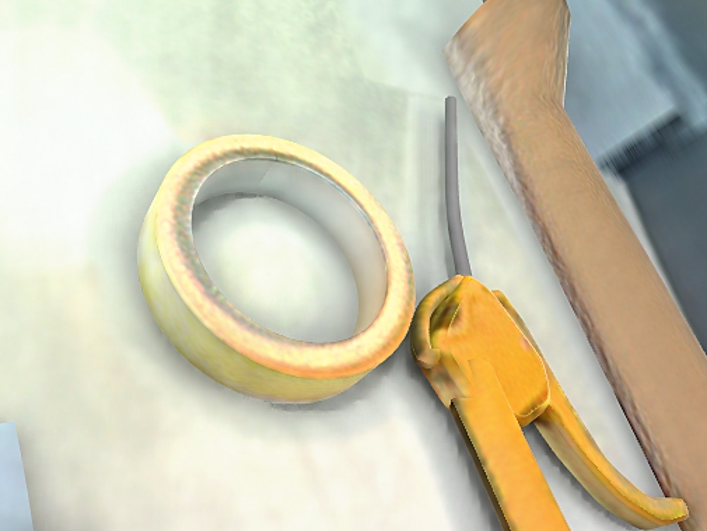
Measure the width of the yellow masking tape roll from the image. I need it in inches. Reply in plain English.
The yellow masking tape roll is approximately 3.6 inches in width.

which of the yellow masking tape roll and the yellow air blow gun does the camera see from farther away
Reply in plain English.
In this photo, of the yellow masking tape roll and the yellow air blow gun, the more distant one is the yellow air blow gun.

